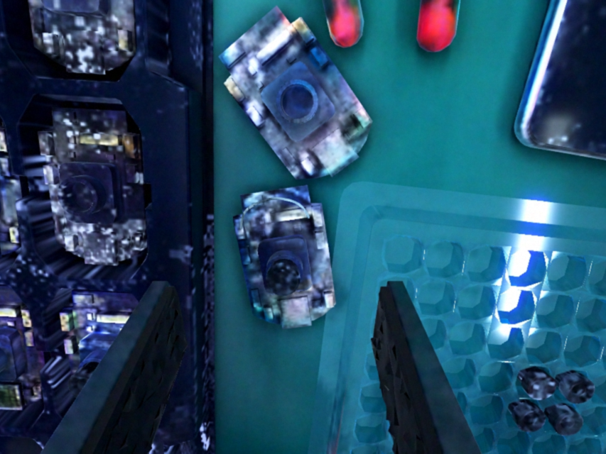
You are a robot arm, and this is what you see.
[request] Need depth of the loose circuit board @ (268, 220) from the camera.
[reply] It's roughly 6.4 inches from the lens.
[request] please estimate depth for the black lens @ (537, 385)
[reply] About 6.7 inches from the camera.
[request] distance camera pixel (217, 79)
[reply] 6.1 inches, roughly.
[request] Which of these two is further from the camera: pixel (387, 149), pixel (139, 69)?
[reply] Pixel (387, 149) is the farther one.
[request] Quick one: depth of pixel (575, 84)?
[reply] It's about 5.7 inches away.
